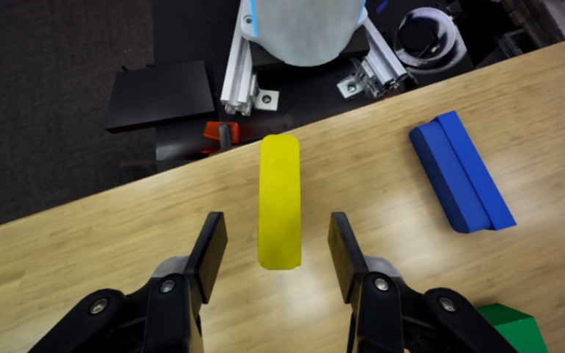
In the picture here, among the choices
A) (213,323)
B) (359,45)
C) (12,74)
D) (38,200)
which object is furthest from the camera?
(12,74)

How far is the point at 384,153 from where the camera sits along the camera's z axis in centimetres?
24.4

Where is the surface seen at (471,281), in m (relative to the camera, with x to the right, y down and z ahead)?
(0.199, 0.111, 0.213)

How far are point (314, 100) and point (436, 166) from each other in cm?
20.2

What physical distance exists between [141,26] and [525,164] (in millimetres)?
1784

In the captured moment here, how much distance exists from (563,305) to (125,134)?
1.49 m

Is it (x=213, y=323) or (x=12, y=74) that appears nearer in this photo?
(x=213, y=323)

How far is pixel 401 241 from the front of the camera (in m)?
0.22

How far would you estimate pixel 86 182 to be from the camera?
1.03 metres

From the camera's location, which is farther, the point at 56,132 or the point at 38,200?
the point at 56,132

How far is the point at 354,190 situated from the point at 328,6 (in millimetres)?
205

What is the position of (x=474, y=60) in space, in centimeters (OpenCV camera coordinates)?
(92.9, -56.3, 97.7)

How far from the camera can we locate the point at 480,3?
883 mm

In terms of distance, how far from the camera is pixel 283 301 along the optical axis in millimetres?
209

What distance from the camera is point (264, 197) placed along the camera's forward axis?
136 mm

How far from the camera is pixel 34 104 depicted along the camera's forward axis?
1.13m

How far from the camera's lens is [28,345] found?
20.1 centimetres
